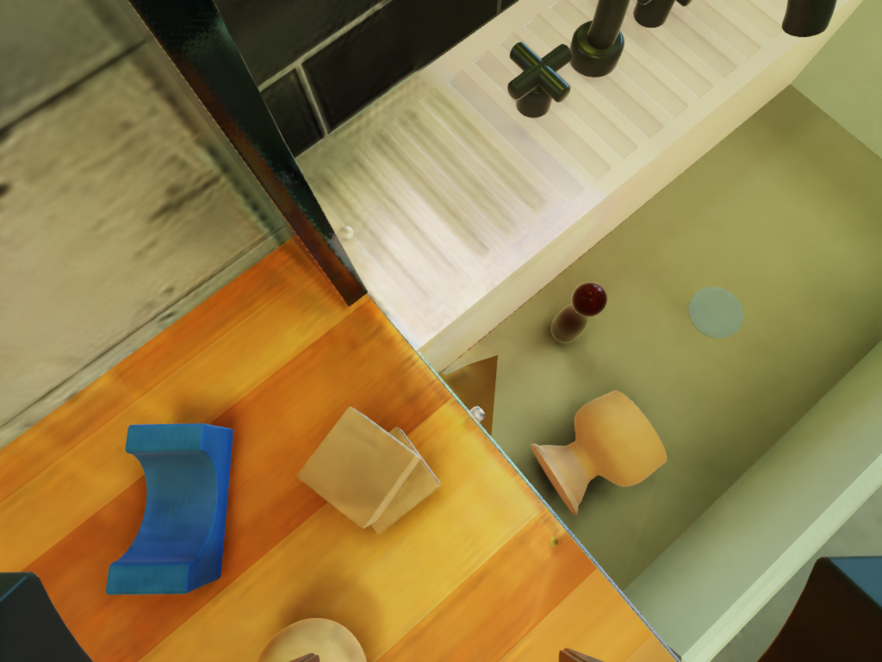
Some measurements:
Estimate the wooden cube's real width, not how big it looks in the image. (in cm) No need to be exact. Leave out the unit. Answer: 3
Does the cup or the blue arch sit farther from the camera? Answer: cup
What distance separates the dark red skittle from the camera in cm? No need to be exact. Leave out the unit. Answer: 26
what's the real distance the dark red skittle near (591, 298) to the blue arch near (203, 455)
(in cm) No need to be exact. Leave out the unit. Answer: 19
